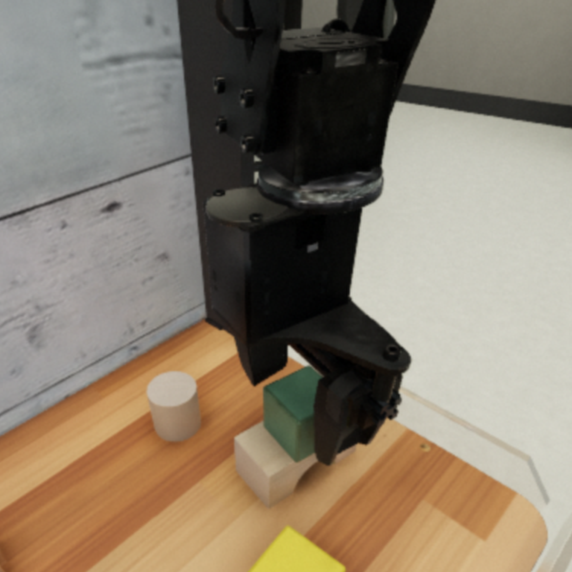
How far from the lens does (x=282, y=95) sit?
0.456 ft

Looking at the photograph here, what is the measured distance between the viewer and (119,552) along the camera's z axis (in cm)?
19.3

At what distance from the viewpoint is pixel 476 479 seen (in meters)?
0.242

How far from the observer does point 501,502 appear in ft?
0.758

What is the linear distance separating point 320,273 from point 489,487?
0.162 m

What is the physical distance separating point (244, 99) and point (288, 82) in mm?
14

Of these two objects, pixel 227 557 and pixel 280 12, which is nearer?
pixel 280 12

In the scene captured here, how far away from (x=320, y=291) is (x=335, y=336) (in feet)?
0.055

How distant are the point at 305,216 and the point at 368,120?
0.103 ft

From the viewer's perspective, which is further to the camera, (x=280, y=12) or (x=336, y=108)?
(x=336, y=108)

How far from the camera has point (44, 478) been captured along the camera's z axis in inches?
8.83

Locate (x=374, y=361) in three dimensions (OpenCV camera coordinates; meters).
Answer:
(0.028, 0.025, 0.150)

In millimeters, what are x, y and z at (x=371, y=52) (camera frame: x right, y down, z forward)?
(21, -59, 135)

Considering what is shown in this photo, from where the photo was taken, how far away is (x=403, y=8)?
0.464ft

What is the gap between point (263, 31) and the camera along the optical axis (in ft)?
0.410

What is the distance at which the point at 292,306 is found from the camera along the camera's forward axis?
160mm

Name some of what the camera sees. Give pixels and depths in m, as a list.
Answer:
- wooden arch block (259, 451): 0.215 m
- wooden cylinder (166, 411): 0.236 m

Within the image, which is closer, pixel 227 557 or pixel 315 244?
pixel 315 244
